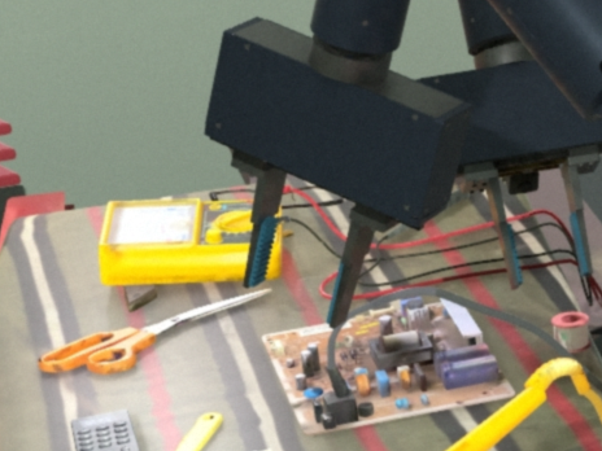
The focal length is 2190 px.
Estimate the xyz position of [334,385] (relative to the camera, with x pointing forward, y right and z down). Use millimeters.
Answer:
(1597, 24, 117)

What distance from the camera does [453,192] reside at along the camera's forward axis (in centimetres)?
201.2

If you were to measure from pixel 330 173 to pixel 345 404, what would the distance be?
0.920 feet

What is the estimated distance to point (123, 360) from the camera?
5.734 ft

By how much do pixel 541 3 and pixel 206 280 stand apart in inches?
27.16

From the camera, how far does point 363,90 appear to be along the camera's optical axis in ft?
4.39

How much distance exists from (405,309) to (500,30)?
24.2 cm

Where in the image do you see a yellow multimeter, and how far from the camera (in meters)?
(186, 231), 1.900 meters

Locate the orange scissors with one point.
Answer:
[125,345]

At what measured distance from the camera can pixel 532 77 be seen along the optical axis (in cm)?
170.2

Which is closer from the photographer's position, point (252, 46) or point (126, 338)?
point (252, 46)

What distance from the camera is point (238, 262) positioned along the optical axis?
188.3 centimetres

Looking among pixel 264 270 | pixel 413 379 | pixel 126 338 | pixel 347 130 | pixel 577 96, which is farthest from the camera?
pixel 126 338

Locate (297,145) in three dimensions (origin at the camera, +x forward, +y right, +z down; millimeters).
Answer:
(1377, -2, -50)

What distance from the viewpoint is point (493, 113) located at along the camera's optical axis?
1694 millimetres

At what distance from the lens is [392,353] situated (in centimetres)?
167.9

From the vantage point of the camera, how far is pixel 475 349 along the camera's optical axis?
5.419ft

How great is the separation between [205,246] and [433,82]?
28.8cm

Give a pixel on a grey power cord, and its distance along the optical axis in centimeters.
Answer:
(563, 353), 154.1 centimeters

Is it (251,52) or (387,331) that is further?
(387,331)
